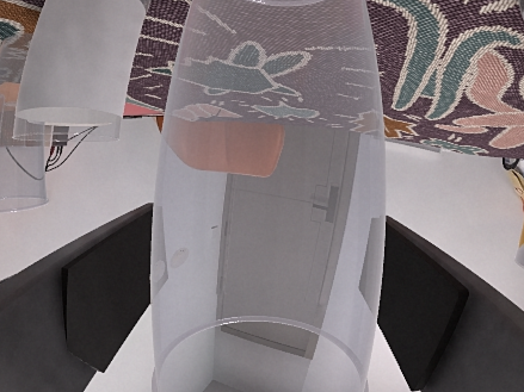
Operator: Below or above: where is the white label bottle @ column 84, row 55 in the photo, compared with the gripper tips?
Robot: above
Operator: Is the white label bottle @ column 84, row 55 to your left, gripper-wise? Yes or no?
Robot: yes
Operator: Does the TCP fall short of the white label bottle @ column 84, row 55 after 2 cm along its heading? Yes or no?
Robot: no
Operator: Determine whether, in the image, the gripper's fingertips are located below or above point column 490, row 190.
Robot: below
